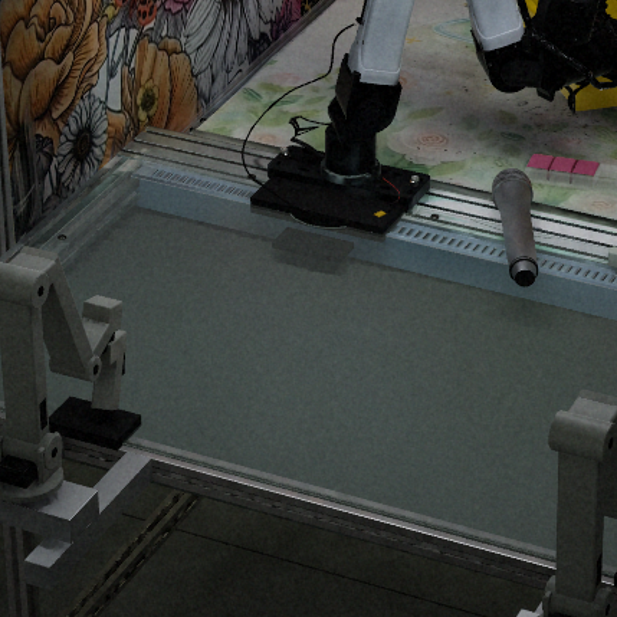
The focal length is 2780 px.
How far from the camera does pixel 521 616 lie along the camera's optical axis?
2714mm

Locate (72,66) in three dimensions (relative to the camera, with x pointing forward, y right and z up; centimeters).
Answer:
(345.3, -29.4, 30.1)

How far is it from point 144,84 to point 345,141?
1.114 ft

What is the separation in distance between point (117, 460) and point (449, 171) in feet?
2.40

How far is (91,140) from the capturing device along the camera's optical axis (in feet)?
11.61

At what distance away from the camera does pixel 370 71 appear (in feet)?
11.17

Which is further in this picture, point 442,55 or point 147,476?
point 442,55

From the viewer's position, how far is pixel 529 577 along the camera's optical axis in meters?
2.85

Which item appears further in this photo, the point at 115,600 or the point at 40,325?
the point at 115,600

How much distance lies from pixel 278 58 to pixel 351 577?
80.0 cm

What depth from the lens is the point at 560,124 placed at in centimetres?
366.4

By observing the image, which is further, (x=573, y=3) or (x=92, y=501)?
(x=573, y=3)

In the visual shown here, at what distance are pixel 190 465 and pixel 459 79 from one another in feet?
3.21

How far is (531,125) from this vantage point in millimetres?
3661

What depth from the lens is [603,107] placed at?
12.146 ft

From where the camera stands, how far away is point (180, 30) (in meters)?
3.70

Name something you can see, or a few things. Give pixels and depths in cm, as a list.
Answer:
- silver microphone (517, 225): 335.7 cm

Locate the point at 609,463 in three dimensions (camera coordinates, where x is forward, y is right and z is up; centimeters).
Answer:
(264.3, 28.5, -14.7)
